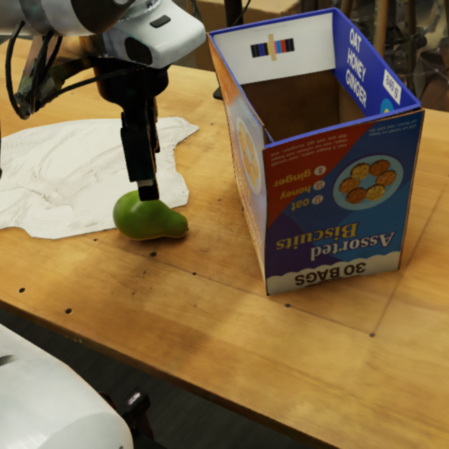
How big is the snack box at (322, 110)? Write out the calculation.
Physical span ≈ 32.7 cm
Edges: (303, 13), (357, 277)
Span in the image = √((357 - 303)² + (277 - 13)²) = 269 px
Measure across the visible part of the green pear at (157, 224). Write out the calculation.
Physical span ≈ 9.7 cm
Edges: (114, 206), (182, 235)
Span in the image = √((182 - 114)² + (235 - 206)²) = 74 px
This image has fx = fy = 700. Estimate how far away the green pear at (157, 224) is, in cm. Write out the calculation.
Distance = focal length × physical span / span in the image = 700 × 9.7 / 74 = 91.8 cm
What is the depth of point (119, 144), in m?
1.11
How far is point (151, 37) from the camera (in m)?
0.63
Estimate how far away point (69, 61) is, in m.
0.68
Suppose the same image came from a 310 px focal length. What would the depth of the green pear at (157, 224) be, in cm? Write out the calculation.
Distance = focal length × physical span / span in the image = 310 × 9.7 / 74 = 40.6 cm
